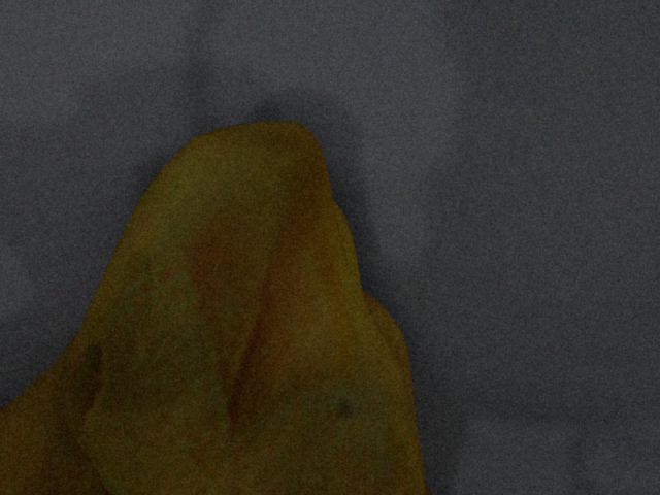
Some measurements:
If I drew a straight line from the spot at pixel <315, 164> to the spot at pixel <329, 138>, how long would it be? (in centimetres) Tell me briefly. It's about 2.8cm.
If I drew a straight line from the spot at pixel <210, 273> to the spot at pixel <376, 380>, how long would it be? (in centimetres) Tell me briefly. It's about 4.4cm.
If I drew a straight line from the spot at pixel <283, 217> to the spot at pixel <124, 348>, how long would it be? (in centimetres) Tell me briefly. It's about 3.6cm.
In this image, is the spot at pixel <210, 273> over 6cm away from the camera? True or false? true
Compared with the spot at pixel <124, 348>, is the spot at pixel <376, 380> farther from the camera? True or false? true
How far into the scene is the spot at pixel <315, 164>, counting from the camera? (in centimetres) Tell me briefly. Estimated at 14.2cm.
